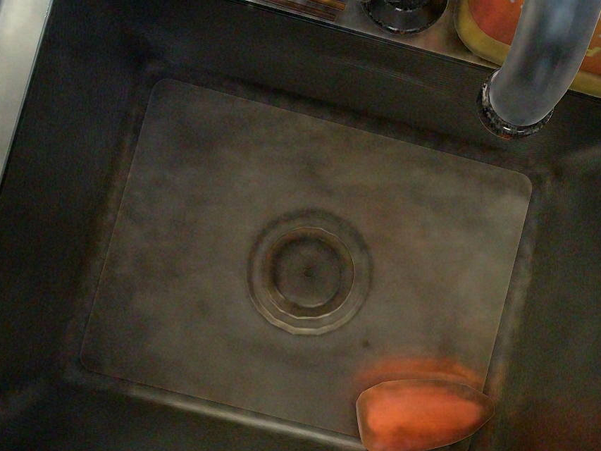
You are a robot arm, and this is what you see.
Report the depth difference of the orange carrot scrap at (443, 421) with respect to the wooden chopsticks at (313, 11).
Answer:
around 12.7cm
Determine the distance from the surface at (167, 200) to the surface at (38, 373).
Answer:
around 17.7cm
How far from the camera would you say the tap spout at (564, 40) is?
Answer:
around 14.1cm
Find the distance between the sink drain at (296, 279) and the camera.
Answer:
around 57.6cm
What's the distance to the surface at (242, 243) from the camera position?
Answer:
around 54.8cm
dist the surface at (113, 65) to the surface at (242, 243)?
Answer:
around 18.5cm
